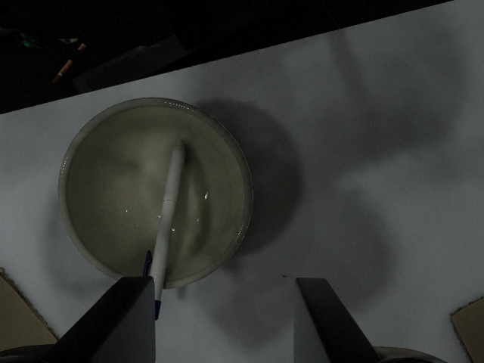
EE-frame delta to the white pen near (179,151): 0.044 meters to the left, 0.040 meters up, 0.206 meters forward
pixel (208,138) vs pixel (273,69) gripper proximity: pixel (208,138)
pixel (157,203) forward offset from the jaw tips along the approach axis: 0.225 meters
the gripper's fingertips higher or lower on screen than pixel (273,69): lower
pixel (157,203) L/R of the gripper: left
